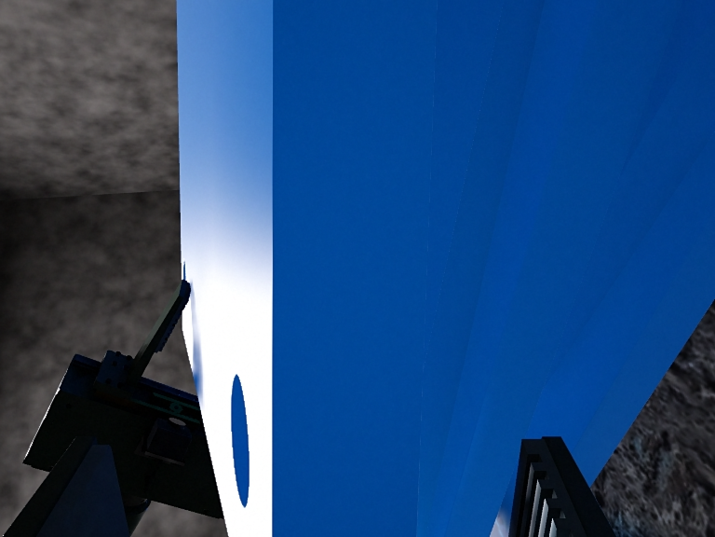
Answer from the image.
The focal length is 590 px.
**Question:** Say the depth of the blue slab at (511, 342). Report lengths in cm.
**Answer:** 29 centimeters or so.

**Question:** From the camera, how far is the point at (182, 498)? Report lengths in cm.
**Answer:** Approximately 44 centimeters.

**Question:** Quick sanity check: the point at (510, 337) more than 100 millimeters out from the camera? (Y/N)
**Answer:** Y

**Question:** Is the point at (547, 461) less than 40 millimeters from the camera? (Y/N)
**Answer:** N

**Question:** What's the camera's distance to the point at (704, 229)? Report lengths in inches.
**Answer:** Estimated at 10 inches.

